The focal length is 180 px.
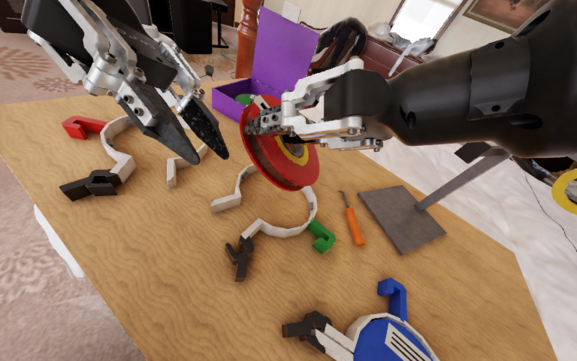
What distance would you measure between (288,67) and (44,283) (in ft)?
3.698

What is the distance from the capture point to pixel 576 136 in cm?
6.8

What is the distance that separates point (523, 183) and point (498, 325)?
1121mm

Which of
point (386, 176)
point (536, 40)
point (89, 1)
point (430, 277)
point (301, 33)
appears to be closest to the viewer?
point (536, 40)

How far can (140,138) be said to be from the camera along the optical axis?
0.341 m

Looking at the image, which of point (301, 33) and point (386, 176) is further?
point (386, 176)

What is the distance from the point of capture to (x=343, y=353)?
0.200 metres

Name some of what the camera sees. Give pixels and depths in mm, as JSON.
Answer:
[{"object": "rack", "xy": [407, 228], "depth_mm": 389}, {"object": "white collar", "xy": [333, 338], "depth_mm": 206}, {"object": "white open ring", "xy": [315, 228], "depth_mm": 304}, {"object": "pick", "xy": [357, 235], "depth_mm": 327}, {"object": "red reel", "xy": [297, 180], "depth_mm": 196}]

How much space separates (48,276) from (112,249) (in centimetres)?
83.7

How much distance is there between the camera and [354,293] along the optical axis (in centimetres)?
27.1

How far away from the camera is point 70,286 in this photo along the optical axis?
2.119 ft

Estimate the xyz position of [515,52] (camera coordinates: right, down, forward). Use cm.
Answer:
(9.5, -5.4, 7.3)

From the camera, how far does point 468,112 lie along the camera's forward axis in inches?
3.29

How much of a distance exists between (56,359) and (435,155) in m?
1.739

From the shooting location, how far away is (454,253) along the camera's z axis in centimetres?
39.5

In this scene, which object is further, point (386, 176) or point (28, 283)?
point (28, 283)

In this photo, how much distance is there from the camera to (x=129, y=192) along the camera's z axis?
0.879 feet

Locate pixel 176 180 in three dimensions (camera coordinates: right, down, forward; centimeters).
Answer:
(-19.6, -0.1, 30.5)
